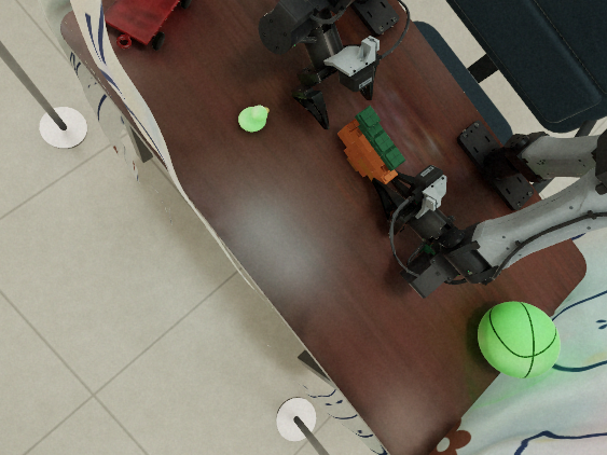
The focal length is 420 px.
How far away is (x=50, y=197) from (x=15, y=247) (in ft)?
0.590

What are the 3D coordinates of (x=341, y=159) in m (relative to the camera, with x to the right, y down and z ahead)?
(0.072, -0.131, 0.800)

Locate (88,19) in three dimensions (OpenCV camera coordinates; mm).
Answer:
(-204, -197, 392)

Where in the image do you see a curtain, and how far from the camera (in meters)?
(92,21), 0.401 meters

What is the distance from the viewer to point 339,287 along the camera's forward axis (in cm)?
76.9

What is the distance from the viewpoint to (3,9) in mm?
1351

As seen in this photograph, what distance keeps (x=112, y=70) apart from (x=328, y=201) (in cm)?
43.5

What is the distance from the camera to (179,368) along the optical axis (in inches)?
53.87

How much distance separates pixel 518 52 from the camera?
1.081 metres

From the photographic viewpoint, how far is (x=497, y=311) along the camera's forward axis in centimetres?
76.8

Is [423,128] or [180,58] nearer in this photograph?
[180,58]

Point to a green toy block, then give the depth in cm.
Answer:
(369, 119), 68.3 cm

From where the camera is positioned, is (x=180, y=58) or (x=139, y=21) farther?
(x=180, y=58)

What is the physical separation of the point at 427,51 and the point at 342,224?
42.7 cm

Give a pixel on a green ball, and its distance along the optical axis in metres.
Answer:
[525, 327], 0.723 metres

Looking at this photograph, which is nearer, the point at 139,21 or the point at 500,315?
the point at 139,21

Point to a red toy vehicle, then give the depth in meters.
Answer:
(143,5), 0.693 meters

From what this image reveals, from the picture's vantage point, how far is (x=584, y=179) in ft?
1.668

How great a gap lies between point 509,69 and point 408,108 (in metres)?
0.474

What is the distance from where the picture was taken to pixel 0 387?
1231 mm

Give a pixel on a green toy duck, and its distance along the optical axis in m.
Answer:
[253, 115], 0.722 m

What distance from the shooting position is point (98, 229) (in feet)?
4.433
